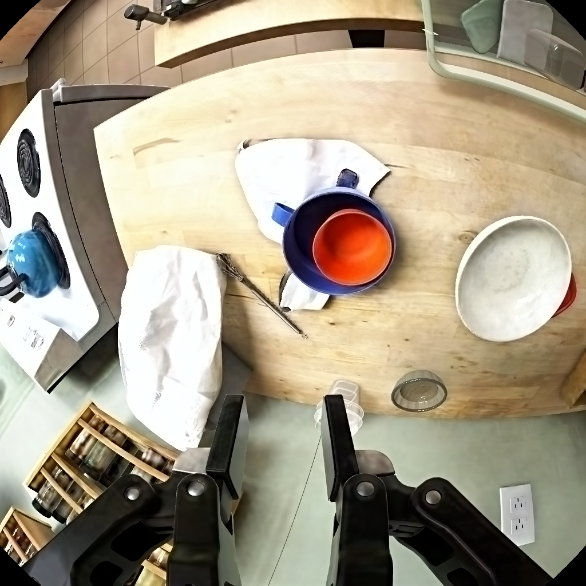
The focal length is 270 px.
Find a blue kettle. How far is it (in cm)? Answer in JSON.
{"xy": [43, 278], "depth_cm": 45.6}
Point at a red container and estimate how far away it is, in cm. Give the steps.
Location: (345, 257)
Endpoints: (327, 278), (376, 219)
Apparent size = √((376 − 327)² + (278 − 219)²) = 77 px
Real size ≈ 7.4 cm
Distance = focal length × real size ÷ apparent size = 270 × 7.4 ÷ 77 = 25.9 cm
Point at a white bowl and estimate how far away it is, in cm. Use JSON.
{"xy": [533, 286], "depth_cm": 22.3}
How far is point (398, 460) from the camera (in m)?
0.364
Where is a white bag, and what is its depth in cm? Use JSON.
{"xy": [186, 349], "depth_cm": 33.5}
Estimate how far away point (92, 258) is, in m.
0.519
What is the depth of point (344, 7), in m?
0.176
